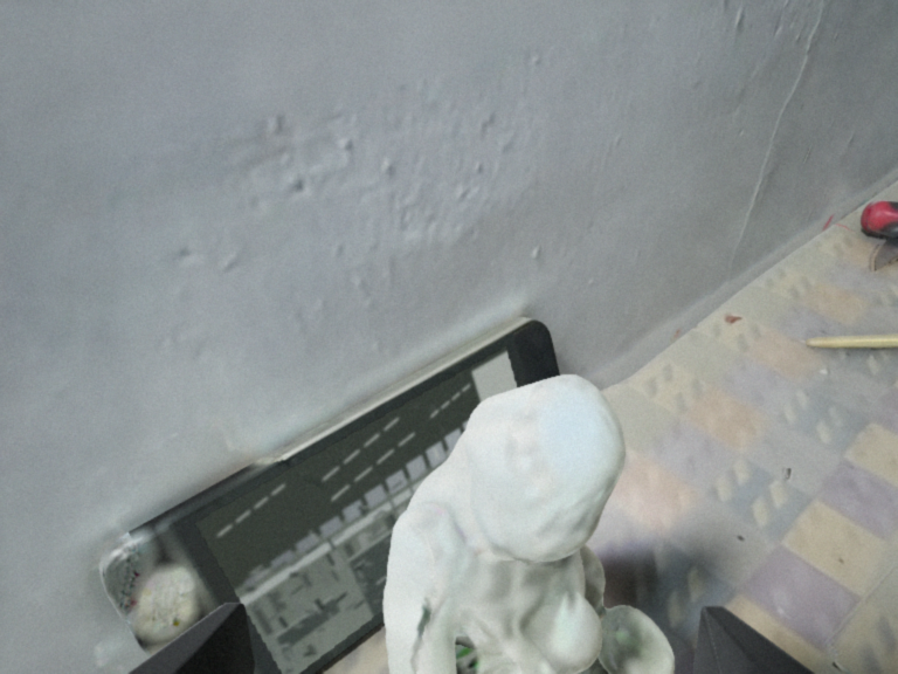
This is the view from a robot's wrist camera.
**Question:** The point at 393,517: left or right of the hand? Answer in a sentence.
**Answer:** The lateral correction needed for the point at 393,517 is to the left.

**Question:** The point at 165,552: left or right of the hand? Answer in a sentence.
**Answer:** The lateral correction needed for the point at 165,552 is to the left.

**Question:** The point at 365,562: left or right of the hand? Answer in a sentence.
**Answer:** The lateral correction needed for the point at 365,562 is to the left.

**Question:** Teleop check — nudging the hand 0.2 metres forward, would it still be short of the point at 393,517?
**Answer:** no

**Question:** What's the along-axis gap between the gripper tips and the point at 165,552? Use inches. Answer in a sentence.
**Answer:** The axial distance from the jaws to the point at 165,552 is 2.4 inches.

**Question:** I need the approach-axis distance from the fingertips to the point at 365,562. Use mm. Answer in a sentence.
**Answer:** Counting only the direction the gripper points, the point at 365,562 is ahead of the jaw tips by 91 millimetres.

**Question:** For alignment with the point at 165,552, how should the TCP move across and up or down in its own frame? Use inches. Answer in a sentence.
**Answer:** The in-plane displacement from the gripper axis to the point at 165,552 amounts to 3.1 inches to the left and 1.4 inches down.

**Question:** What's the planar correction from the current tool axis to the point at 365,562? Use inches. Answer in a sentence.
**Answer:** The alignment correction needed for the point at 365,562 in gripper coordinates is 1.3 inches to the left and 2.4 inches down.

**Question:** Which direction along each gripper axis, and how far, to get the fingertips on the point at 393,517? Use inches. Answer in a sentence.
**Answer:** Measured from the fingertips in the gripper's own frame, the point at 393,517 lies 1.0 inches to the left, 2.0 inches down and 3.9 inches forward.

